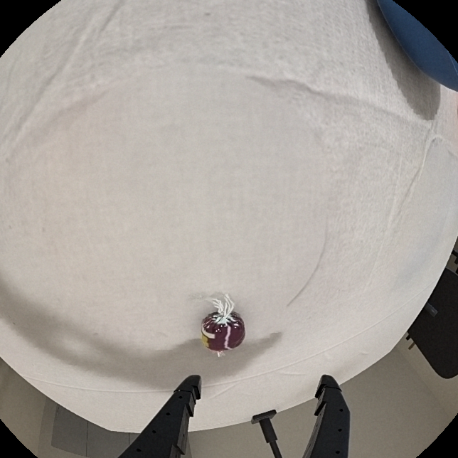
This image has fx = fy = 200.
Query: In the wrist camera, up or down from the end effector centerline, how far is the wrapped candy? Use a full sentence.
Result: Aligning the fingers with the wrapped candy, as seen in the wrist camera, takes a vertical move of 0.4 inches up.
Query: The distance from the gripper fingertips to the surface at (x=260, y=358) is what? Use a full sentence.
Result: From the end effector fingertips to the surface at (x=260, y=358) it is 3.7 inches.
Query: wrist camera: gripper needs up or down to point at the surface at (x=243, y=116)? Use a full sentence.
Result: To aim directly at the surface at (x=243, y=116), the end effector must shift, in its own camera frame, up.
Query: How much must you move, and which ways, to put your fingers on the surface at (x=183, y=63)? Use a full sentence.
Result: The move that takes the tool tip to the surface at (x=183, y=63), in its own frame, is 0.7 inches left, 5.4 inches up and 0.4 inches forward.
